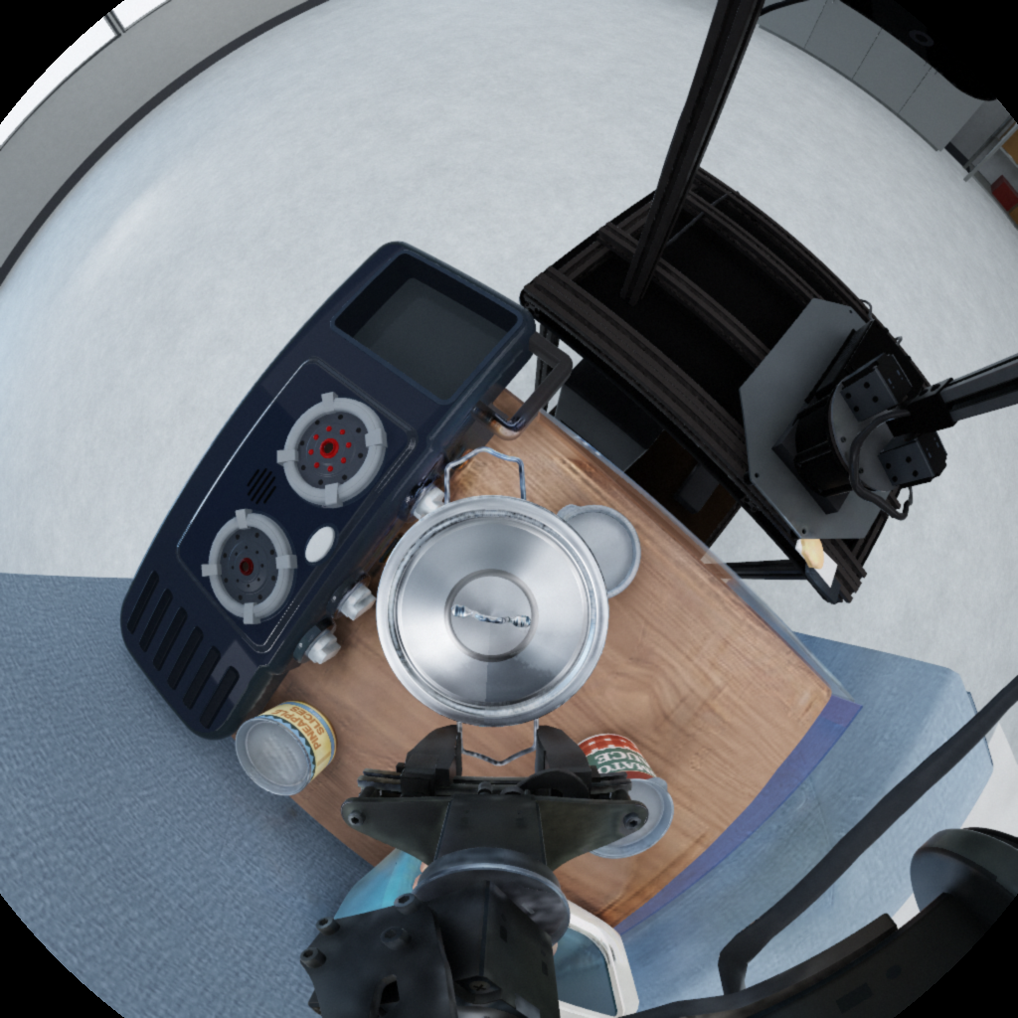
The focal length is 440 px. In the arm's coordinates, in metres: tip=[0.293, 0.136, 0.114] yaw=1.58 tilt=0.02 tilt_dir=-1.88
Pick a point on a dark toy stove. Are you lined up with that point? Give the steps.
Dark toy stove: pixel (361, 398)
Where the gripper would land: (506, 678)
Offset right in the picture ≈ -0.105 m
Offset up in the picture ≈ 0.207 m
Picture right, in the arm's axes = (cos(yaw), sin(yaw)) = (cos(1.58), sin(1.58)) = (-0.009, 1.000)
Picture up, in the arm's axes = (-sin(yaw), cos(yaw)) = (-1.000, -0.009)
Move = offset right × picture right + offset up × picture up = -0.105 × (-0.009, 1.000) + 0.207 × (-1.000, -0.009) = (-0.206, -0.107) m
Goal = tip + move = (0.293, 0.136) + (-0.206, -0.107) = (0.087, 0.029) m
Length of the move = √((-0.206)² + (-0.107)²) = 0.232 m
Lined up (within 0.02 m)? 0.232 ≥ 0.02, so no
